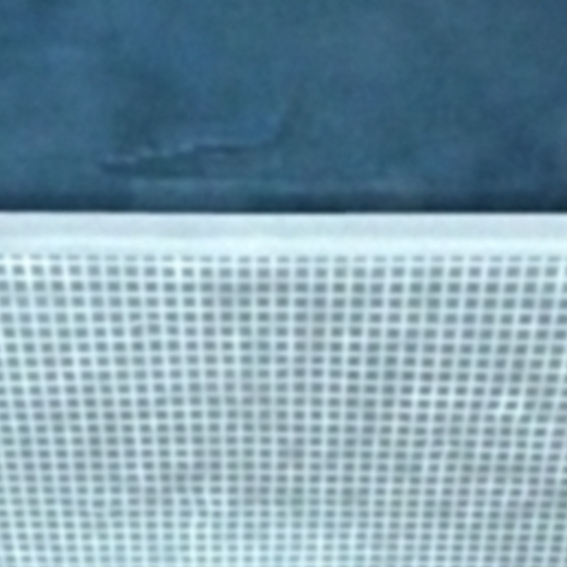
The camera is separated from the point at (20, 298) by 208 millimetres.
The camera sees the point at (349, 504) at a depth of 237 millimetres.
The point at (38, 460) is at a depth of 229 millimetres.
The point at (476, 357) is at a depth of 216 millimetres.
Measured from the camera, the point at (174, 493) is 234 millimetres away.
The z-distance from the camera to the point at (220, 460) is 229 millimetres.
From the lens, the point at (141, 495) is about 234 millimetres away.
